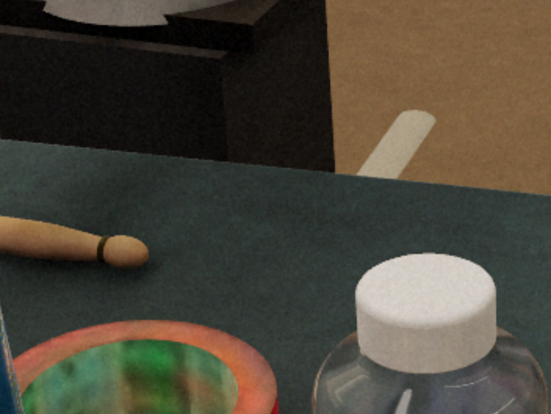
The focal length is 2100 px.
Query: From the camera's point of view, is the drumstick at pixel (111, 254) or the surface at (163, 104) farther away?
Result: The surface at (163, 104)
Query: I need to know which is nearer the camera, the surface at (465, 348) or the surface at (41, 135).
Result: The surface at (465, 348)
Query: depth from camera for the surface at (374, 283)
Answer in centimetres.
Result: 50 cm
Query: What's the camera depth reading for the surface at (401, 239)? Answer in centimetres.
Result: 89 cm
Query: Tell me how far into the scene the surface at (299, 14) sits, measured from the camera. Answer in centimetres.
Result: 117 cm
